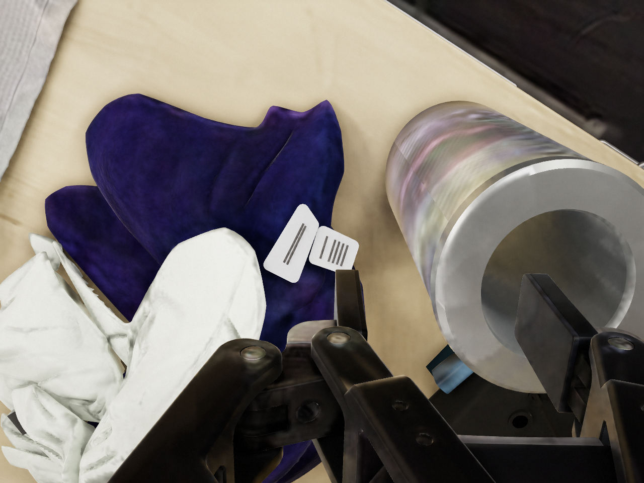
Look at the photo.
Aligning the fingers with point (278,125), as seen in the wrist camera, takes a vertical move of 21 millimetres up.
Measured along the approach axis, the fingertips are short of point (366,191) by 190 millimetres.
The side-to-side move that centers the gripper on point (278,125) is 60 millimetres to the left.
